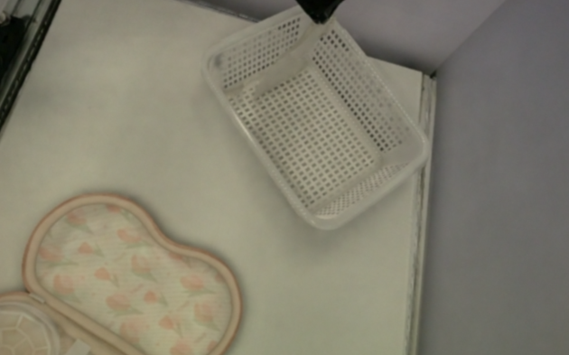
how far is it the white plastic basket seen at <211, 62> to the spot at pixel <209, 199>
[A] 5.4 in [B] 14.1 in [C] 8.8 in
[C] 8.8 in
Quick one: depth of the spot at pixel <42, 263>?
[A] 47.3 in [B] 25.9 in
[B] 25.9 in
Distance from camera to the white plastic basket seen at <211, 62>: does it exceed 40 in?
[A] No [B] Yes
[A] No
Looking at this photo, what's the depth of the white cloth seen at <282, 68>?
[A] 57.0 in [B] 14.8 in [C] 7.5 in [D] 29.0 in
[D] 29.0 in
